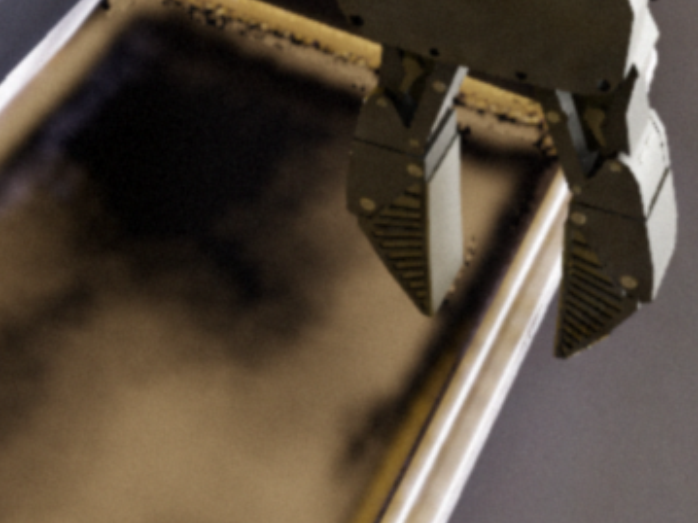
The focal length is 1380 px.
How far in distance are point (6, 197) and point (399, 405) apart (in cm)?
17.6

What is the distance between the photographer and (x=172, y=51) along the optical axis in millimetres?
600

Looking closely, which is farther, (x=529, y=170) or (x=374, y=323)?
(x=529, y=170)

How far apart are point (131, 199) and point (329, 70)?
0.107 m

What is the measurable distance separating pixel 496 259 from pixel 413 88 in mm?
145

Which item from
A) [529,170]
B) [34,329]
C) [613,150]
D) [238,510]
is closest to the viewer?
[613,150]

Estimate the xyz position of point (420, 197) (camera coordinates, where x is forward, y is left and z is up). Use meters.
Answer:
(0.427, -0.022, 0.020)

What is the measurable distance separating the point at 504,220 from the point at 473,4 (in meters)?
0.215

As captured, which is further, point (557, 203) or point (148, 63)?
point (148, 63)

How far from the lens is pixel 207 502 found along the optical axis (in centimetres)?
46.8

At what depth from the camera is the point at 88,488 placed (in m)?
0.470

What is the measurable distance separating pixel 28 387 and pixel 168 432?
52 mm

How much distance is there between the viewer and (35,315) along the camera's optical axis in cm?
51.2

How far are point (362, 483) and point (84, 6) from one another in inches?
9.97

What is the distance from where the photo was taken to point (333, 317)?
51.6cm

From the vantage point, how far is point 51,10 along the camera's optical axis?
583 mm

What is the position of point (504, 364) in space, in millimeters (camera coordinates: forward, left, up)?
(445, -50, -33)

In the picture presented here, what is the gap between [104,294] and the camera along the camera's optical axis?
1.702 ft

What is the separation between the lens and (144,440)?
0.482m

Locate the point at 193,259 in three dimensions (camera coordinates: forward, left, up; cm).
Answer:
(53.1, 5.8, 0.1)

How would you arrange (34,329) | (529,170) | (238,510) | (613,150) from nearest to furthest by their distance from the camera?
(613,150) < (238,510) < (34,329) < (529,170)

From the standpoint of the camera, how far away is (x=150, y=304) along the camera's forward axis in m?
0.517
